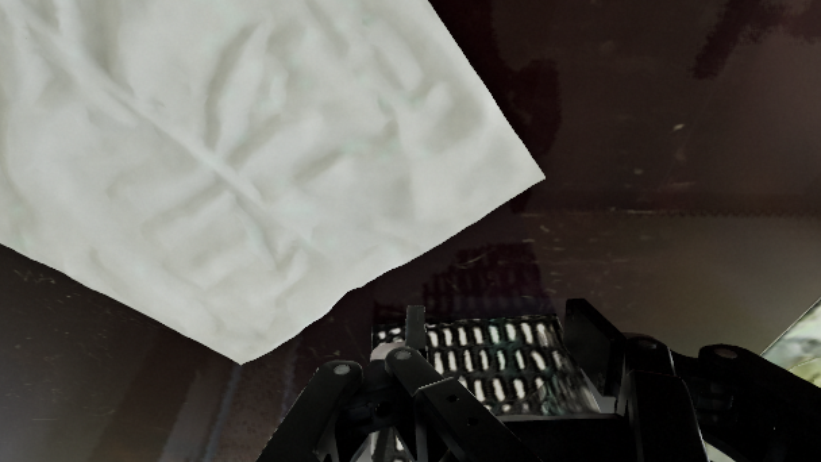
Lining up with the spot at pixel (731, 68) — what's the left/right and up/down move for the gripper? Right 7.8cm / up 9.7cm.
Lining up with the spot at pixel (126, 247) — what's the left/right and up/down move for the gripper? Left 17.1cm / up 2.5cm.
Lining up with the spot at pixel (408, 253) — what's the left/right and up/down move for the gripper? Left 3.7cm / up 2.1cm.
